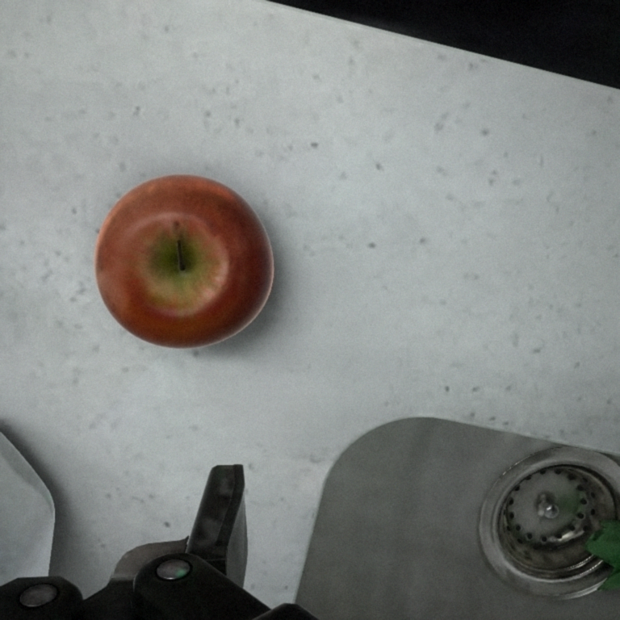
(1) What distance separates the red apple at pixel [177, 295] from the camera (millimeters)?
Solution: 259 mm
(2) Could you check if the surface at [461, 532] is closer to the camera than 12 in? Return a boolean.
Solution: False
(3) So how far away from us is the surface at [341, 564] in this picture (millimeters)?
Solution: 510 mm
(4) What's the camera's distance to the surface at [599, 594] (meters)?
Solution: 0.52 m
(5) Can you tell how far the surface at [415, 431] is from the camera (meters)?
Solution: 0.49 m
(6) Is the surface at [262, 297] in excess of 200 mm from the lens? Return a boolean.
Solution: True
